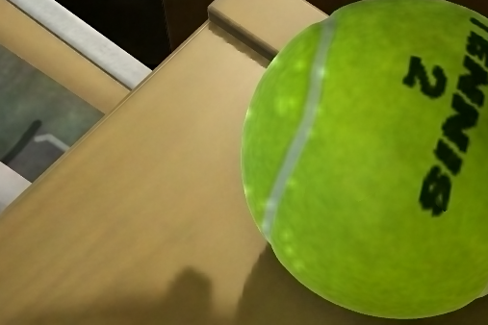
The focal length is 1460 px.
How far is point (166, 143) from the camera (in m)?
0.345
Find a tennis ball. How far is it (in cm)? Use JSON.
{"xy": [423, 160], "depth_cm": 26.9}
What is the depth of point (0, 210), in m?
0.370
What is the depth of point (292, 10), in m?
0.360
